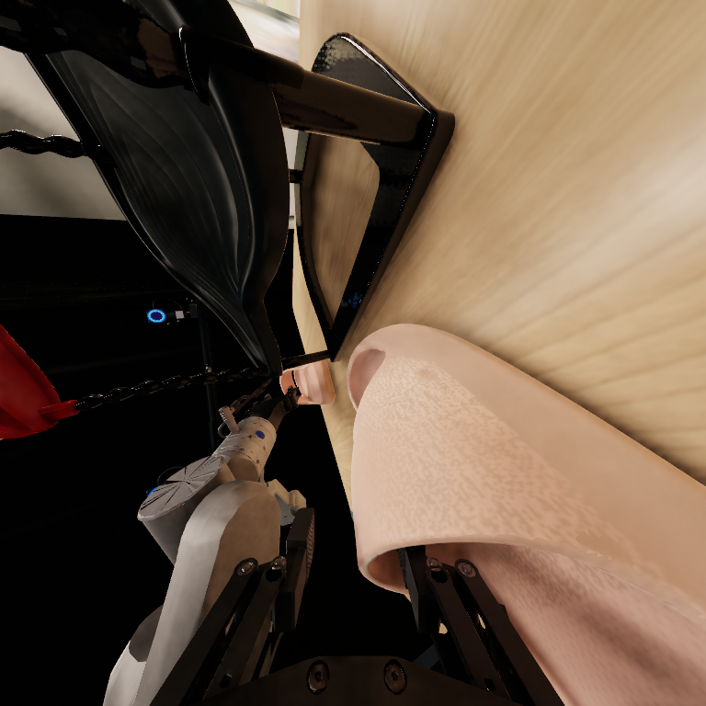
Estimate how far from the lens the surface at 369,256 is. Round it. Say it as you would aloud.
seventeen centimetres
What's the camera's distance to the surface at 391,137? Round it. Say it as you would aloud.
ten centimetres
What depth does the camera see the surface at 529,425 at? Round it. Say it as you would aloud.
seven centimetres
